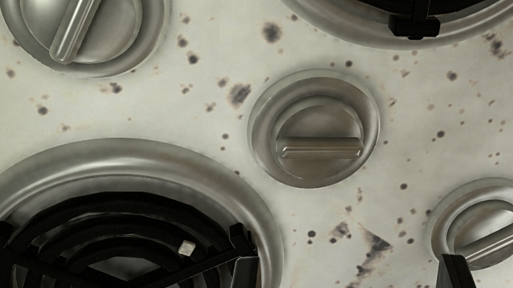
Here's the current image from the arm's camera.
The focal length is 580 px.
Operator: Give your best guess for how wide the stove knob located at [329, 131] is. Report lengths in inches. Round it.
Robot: Roughly 2 inches.
